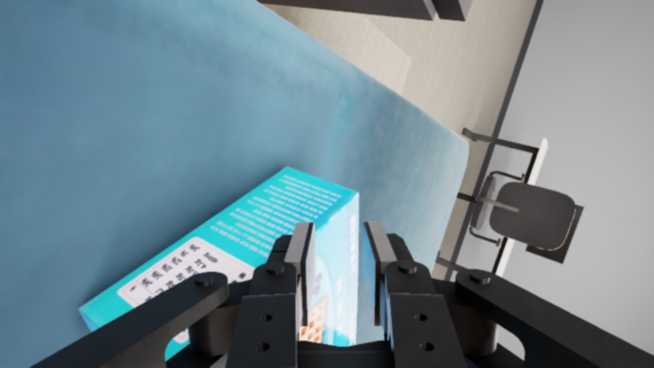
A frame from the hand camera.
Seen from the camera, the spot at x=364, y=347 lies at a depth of 82 mm.
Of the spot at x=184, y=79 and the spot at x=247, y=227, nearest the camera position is the spot at x=184, y=79.
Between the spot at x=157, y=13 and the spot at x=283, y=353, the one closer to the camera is the spot at x=283, y=353.
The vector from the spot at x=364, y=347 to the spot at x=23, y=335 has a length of 141 mm.
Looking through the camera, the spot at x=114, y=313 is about 161 mm away.
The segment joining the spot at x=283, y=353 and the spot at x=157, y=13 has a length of 141 mm.
